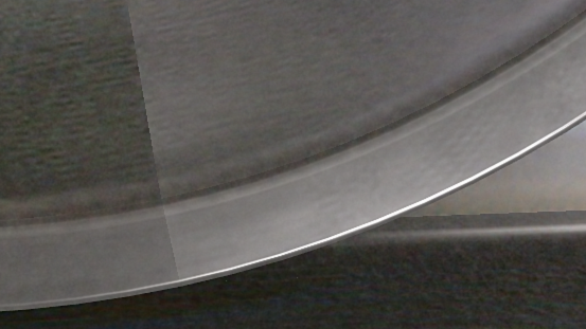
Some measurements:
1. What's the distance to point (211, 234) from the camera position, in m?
~0.231 m.
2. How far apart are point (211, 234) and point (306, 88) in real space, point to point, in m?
~0.032 m.
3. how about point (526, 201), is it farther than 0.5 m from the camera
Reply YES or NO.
NO.
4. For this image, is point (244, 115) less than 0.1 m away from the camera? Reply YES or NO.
NO.
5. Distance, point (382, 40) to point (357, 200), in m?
~0.031 m.
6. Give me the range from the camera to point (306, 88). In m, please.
~0.238 m.
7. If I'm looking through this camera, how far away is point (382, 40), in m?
~0.240 m.
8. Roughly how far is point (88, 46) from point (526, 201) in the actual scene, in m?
~0.133 m.
